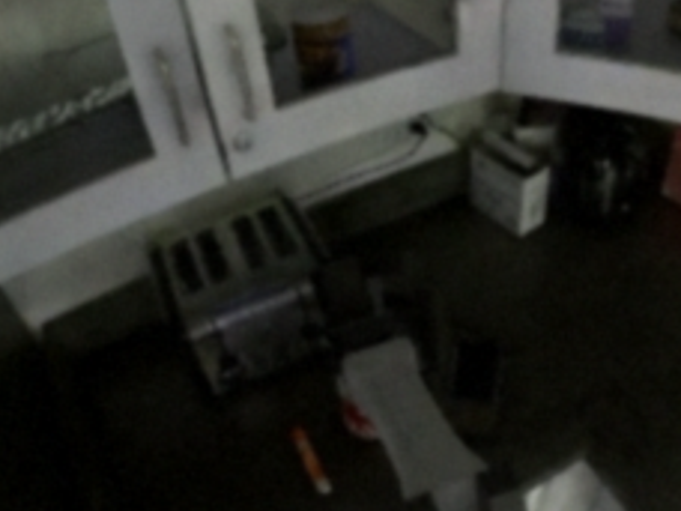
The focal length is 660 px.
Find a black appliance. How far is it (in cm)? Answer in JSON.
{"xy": [595, 144], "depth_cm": 115.9}
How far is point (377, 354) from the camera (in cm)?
58.7
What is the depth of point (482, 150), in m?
1.246
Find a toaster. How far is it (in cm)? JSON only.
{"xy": [216, 288], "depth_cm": 99.0}
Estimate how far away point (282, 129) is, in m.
0.691
